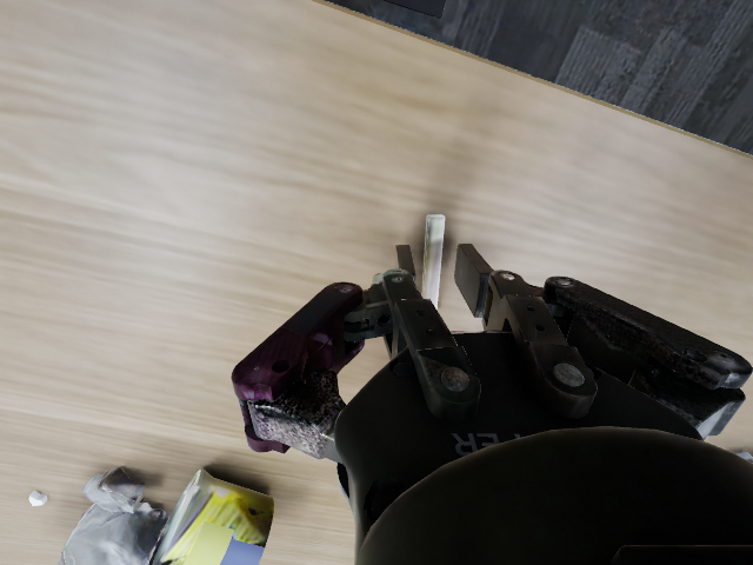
Query: How far does the TCP still need to travel forward to reach the level of the spot at pixel x=233, y=79 in inches?
Result: 0.3
Query: How far is the fingertip position from the spot at pixel x=280, y=52 in inches?
Result: 4.5
Query: Where does the spot at pixel x=233, y=79 sit, left or right, with respect to the gripper?
Result: left
Query: In this picture, the spot at pixel x=22, y=154 is left of the gripper or right?
Result: left
Query: 0.8 inches forward along the gripper axis — would that still leave it short of the spot at pixel x=22, y=154?
Result: Nope
